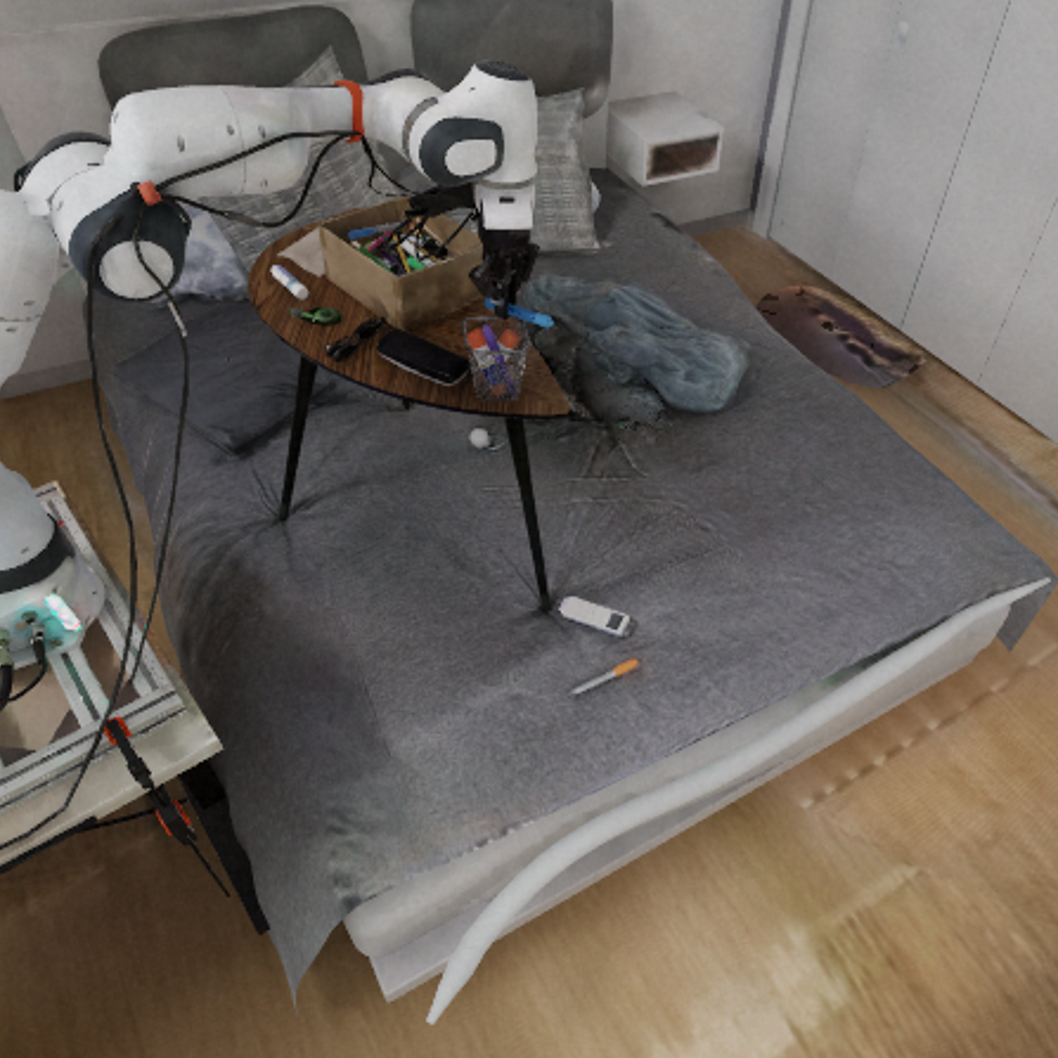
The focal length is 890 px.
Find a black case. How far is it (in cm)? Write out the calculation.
Location: (405, 353)
Edges: (381, 338), (463, 376)
Apparent span = sqrt((463 - 381)**2 + (376 - 338)**2) = 90 px
True span ~ 15.5 cm
Distance from the camera = focal length * true span / apparent span = 890 * 15.5 / 90 = 153.3 cm
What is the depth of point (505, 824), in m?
1.46
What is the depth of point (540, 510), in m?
1.92
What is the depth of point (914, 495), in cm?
205.9
